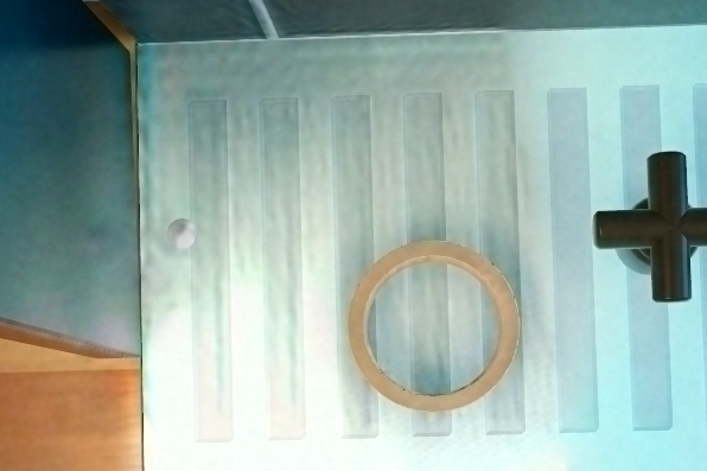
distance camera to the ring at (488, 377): 252 mm.
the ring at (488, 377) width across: 40 mm.
